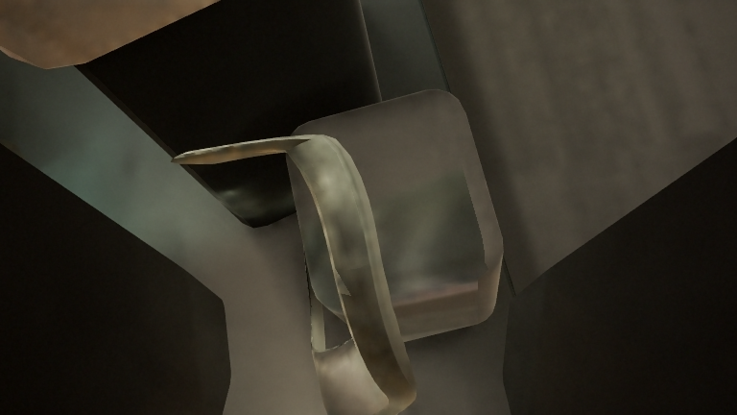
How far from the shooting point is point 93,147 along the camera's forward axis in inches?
8.37

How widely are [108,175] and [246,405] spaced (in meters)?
0.08

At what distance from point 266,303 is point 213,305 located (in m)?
0.11

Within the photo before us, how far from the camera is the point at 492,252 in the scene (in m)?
0.12

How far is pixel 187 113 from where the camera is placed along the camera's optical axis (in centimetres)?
12.9

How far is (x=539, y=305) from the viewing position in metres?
0.07

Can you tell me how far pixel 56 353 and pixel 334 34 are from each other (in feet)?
0.31

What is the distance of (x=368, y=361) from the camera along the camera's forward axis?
0.248 ft

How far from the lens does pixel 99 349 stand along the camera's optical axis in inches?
1.94

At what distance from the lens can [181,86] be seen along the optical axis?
12.1cm

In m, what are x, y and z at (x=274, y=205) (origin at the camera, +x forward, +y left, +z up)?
(0.186, 0.024, 0.001)

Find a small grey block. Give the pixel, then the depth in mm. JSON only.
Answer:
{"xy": [420, 174], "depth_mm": 125}

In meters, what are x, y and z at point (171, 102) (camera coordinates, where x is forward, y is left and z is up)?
(0.124, 0.033, 0.018)

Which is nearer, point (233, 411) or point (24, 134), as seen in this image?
point (233, 411)

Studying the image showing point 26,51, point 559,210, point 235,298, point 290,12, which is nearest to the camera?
point 26,51

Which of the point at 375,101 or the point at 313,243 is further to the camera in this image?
the point at 375,101

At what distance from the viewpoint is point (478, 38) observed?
40.80 inches
